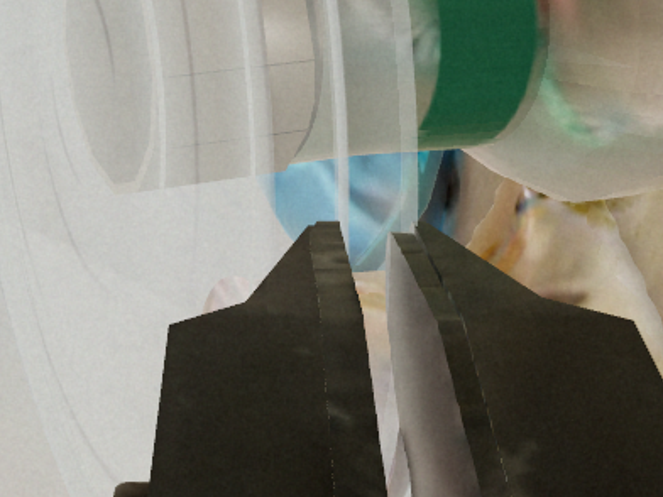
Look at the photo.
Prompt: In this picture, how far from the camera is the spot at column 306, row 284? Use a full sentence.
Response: From the lens, the spot at column 306, row 284 is about 4.3 inches away.

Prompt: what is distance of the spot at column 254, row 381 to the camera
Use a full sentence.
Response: From the look of it, the spot at column 254, row 381 is 3.6 inches from the camera.

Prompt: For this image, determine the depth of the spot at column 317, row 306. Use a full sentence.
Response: The camera depth at the spot at column 317, row 306 is 4.0 inches.

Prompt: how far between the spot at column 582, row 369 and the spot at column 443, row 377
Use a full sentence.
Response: The estimated distance from the spot at column 443, row 377 to the spot at column 582, row 369 is 0.3 inches.

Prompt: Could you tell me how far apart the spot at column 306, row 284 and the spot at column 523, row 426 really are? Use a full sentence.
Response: The 3D distance between the spot at column 306, row 284 and the spot at column 523, row 426 comes to 1.0 inches.

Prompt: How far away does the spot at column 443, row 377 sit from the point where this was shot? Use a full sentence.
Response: Measured from the camera, the spot at column 443, row 377 is 3.7 inches away.

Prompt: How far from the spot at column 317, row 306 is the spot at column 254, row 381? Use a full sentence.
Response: The real-world distance between the spot at column 254, row 381 and the spot at column 317, row 306 is approximately 0.5 inches.

